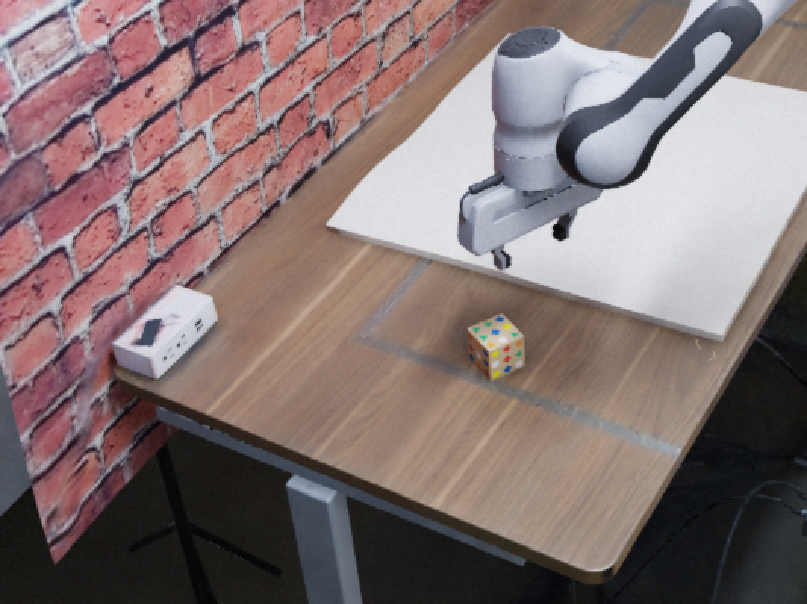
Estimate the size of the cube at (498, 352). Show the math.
True size ≈ 7.5 cm
Opposite edges: (484, 321), (508, 373)
Size in pixels = sqrt((508 - 484)^2 + (373 - 321)^2) = 57 px
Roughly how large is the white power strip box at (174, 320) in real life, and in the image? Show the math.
True size ≈ 14.8 cm
Opposite edges: (127, 369), (202, 293)
Size in pixels = sqrt((202 - 127)^2 + (369 - 293)^2) = 107 px
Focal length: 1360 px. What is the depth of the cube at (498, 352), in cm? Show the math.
Distance from the camera = focal length * true size / size in pixels = 1360 * 7.5 / 57 = 178.9 cm
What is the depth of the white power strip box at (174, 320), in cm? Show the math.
Distance from the camera = focal length * true size / size in pixels = 1360 * 14.8 / 107 = 188.1 cm
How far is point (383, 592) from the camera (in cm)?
261.3
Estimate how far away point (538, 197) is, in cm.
162.5
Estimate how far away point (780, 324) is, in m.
3.028
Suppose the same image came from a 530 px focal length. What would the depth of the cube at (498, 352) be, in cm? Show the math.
Distance from the camera = focal length * true size / size in pixels = 530 * 7.5 / 57 = 69.7 cm
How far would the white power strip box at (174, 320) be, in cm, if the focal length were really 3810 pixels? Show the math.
Distance from the camera = focal length * true size / size in pixels = 3810 * 14.8 / 107 = 527.0 cm
